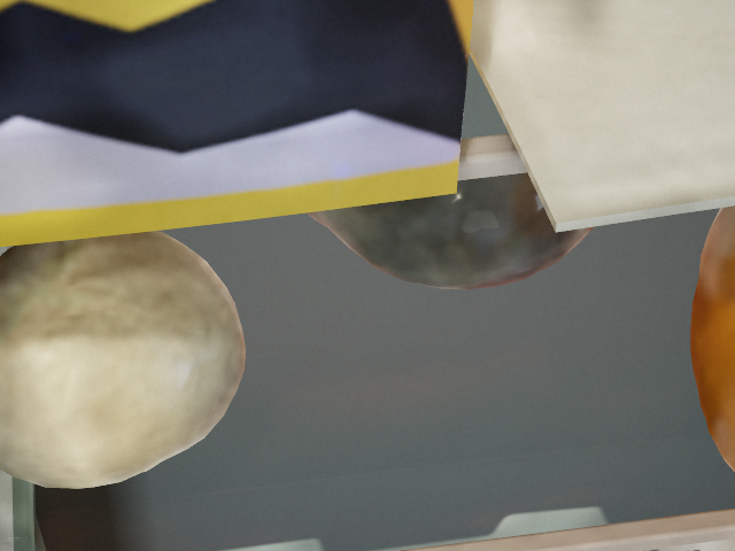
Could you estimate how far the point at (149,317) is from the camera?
About 51.5 cm
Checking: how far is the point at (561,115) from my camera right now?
About 40.1 cm
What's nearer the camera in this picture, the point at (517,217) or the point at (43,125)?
The point at (43,125)
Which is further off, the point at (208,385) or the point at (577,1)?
The point at (208,385)
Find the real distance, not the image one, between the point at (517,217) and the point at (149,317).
About 10.6 cm
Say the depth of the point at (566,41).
About 41.6 cm
